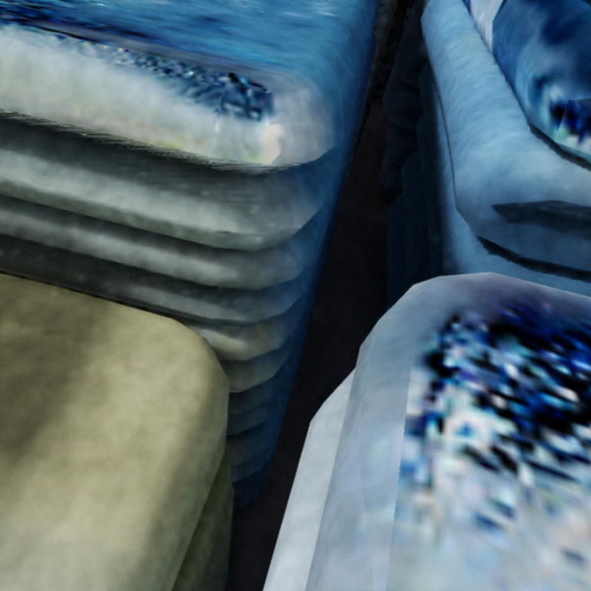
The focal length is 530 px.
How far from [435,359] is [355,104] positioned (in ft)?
0.418

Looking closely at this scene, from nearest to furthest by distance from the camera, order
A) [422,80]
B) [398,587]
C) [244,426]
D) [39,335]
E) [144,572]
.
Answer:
1. [398,587]
2. [144,572]
3. [39,335]
4. [244,426]
5. [422,80]

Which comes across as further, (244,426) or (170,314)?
(244,426)

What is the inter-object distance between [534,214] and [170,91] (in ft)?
0.248

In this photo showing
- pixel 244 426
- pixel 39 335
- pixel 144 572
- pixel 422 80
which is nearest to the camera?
pixel 144 572

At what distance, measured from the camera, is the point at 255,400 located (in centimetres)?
12.4

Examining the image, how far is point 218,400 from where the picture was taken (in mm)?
89

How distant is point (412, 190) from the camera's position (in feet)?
0.776

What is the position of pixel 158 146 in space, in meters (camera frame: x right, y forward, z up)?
(-0.020, 0.075, 0.021)

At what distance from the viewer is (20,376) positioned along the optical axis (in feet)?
0.278

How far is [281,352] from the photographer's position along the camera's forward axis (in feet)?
0.400

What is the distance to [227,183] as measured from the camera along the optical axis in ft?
0.274

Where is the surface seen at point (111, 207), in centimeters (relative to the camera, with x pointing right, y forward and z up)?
(-3.0, 8.6, 1.4)

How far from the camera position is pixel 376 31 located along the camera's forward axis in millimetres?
250

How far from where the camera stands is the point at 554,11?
10.6 cm

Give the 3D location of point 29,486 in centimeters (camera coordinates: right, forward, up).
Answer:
(-3.7, 7.3, -2.7)

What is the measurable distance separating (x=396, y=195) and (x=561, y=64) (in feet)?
0.702

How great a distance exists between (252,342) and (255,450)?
1.60 inches

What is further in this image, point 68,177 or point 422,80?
point 422,80

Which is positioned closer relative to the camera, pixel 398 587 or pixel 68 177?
pixel 398 587

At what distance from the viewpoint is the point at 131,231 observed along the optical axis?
0.094m

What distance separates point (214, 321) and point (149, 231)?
21mm

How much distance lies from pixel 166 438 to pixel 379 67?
361mm
